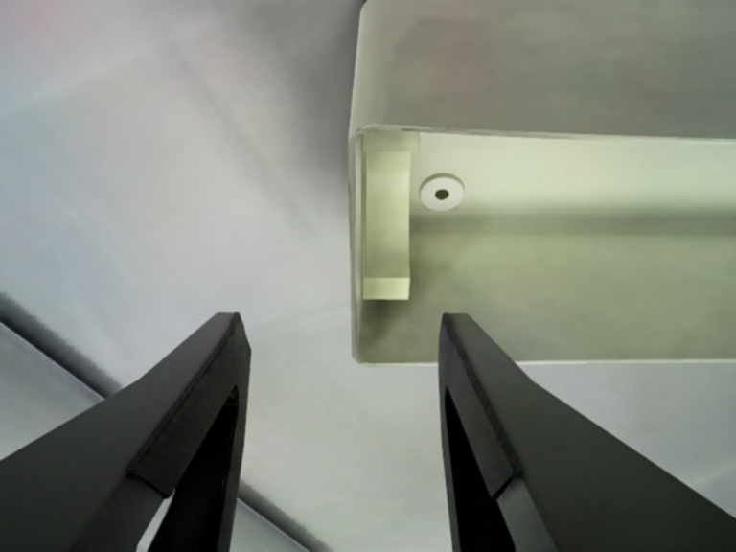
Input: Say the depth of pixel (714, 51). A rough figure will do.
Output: About 17 cm
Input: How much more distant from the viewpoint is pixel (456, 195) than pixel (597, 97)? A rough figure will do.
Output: About 8 cm
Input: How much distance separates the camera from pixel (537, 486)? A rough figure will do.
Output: About 7 cm
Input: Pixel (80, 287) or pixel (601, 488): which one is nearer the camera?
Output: Pixel (601, 488)
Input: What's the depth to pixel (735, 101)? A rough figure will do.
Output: About 16 cm
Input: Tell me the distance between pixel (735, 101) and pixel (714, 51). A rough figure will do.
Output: About 2 cm
